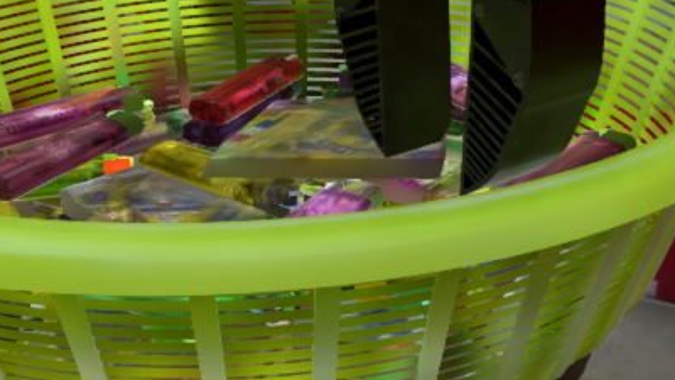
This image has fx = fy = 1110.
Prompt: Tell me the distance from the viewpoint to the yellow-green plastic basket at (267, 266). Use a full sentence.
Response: In this image, the depth of the yellow-green plastic basket at (267, 266) is roughly 23.4 cm.

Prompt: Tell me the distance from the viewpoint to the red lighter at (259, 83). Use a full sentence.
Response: In this image, the depth of the red lighter at (259, 83) is roughly 51.0 cm.

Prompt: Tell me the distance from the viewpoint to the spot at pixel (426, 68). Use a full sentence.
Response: In this image, the depth of the spot at pixel (426, 68) is roughly 34.3 cm.

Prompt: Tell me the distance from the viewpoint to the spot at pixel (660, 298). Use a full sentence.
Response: In this image, the depth of the spot at pixel (660, 298) is roughly 115.7 cm.

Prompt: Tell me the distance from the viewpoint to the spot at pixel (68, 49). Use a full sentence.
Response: In this image, the depth of the spot at pixel (68, 49) is roughly 52.9 cm.

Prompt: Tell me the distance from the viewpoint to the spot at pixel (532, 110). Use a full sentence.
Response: In this image, the depth of the spot at pixel (532, 110) is roughly 28.8 cm.

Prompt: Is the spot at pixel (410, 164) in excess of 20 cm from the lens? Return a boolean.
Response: true

